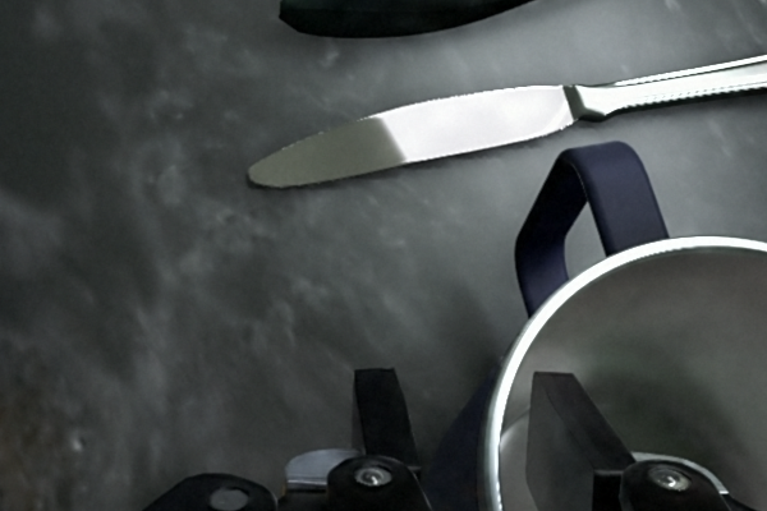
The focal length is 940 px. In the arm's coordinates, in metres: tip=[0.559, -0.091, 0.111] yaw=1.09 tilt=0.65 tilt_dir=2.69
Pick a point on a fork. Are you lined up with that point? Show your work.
Fork: at (329, 21)
Spot straight below the gripper: (408, 490)
Gap right in the picture ≈ -0.023 m
Gap up in the picture ≈ 0.141 m
Picture right, in the arm's axes = (cos(yaw), sin(yaw)) = (cos(1.09), sin(1.09)) = (0.462, 0.887)
Picture up, in the arm's axes = (-sin(yaw), cos(yaw)) = (-0.887, 0.462)
Move = gap right × picture right + gap up × picture up = -0.023 × (0.462, 0.887) + 0.141 × (-0.887, 0.462) = (-0.136, 0.045) m
Goal = tip + move = (0.559, -0.091) + (-0.136, 0.045) = (0.423, -0.046) m
Distance to move = √((-0.136)² + 0.045²) = 0.143 m
Lined up (within 0.02 m)? 0.143 ≥ 0.02, so no
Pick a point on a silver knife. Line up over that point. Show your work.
Silver knife: at (425, 128)
Spot straight below the gripper: (408, 490)
Gap right in the picture ≈ 0.007 m
Gap up in the picture ≈ 0.108 m
Picture right, in the arm's axes = (cos(yaw), sin(yaw)) = (cos(1.09), sin(1.09)) = (0.462, 0.887)
Picture up, in the arm's axes = (-sin(yaw), cos(yaw)) = (-0.887, 0.462)
Move = gap right × picture right + gap up × picture up = 0.007 × (0.462, 0.887) + 0.108 × (-0.887, 0.462) = (-0.093, 0.056) m
Goal = tip + move = (0.559, -0.091) + (-0.093, 0.056) = (0.466, -0.035) m
Distance to move = √((-0.093)² + 0.056²) = 0.109 m
Lined up to begin with (within 0.02 m)? 0.109 ≥ 0.02, so no
